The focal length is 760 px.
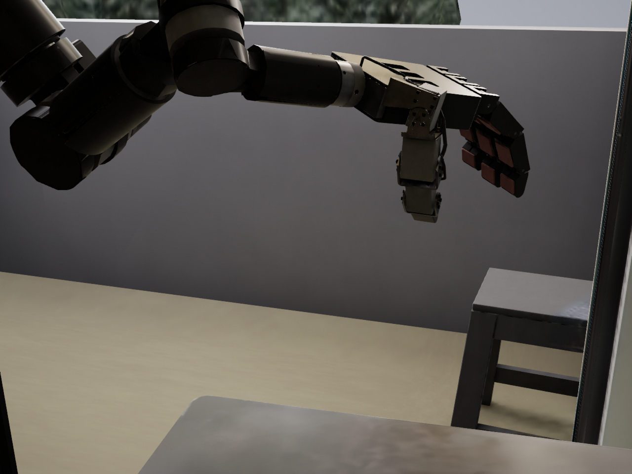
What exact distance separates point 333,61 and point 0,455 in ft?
4.819

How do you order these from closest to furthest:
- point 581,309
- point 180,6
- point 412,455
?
point 180,6, point 412,455, point 581,309

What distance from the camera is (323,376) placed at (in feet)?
7.960

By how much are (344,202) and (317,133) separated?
0.260 metres

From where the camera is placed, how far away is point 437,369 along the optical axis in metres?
2.461

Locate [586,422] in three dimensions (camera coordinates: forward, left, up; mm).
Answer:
(1226, -438, -301)

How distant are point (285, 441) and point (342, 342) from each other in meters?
1.762

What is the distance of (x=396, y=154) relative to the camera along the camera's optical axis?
255.3 cm

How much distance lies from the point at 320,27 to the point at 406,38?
0.288 metres

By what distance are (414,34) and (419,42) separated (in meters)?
0.032

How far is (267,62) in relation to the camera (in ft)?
2.243

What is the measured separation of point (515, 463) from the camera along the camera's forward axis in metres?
0.841

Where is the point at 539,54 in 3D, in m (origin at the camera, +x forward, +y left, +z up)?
(2.309, -0.682, 0.557)

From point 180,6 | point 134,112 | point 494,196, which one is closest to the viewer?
point 180,6

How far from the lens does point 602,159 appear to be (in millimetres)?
2355

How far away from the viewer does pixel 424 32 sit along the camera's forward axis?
2.392 m

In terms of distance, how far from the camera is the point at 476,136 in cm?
93.2

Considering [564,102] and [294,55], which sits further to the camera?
[564,102]

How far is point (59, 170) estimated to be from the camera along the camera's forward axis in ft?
2.857

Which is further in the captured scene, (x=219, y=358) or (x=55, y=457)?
(x=219, y=358)

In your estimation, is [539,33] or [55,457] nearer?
[55,457]

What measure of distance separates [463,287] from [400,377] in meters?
0.430

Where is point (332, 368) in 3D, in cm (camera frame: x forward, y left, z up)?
(247.5, -5.2, -42.8)
